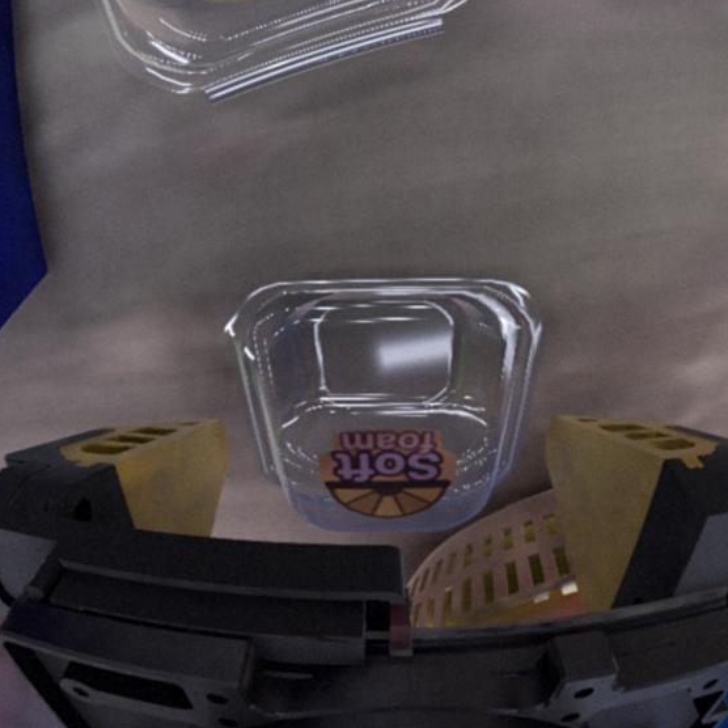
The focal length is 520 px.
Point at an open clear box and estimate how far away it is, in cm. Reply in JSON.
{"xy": [415, 448], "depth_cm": 11.4}
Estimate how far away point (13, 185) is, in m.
0.116
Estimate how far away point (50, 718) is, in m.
0.190
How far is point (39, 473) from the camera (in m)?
0.073
